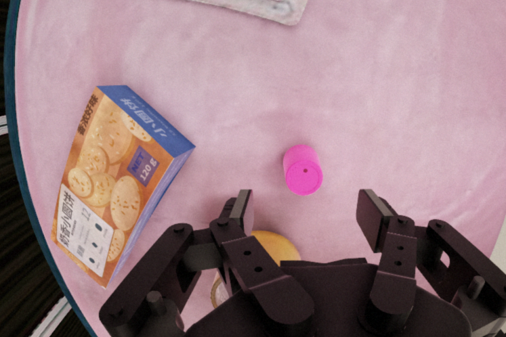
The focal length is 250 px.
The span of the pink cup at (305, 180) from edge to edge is 2.6 centimeters.
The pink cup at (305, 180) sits 17.8 centimeters from the camera.
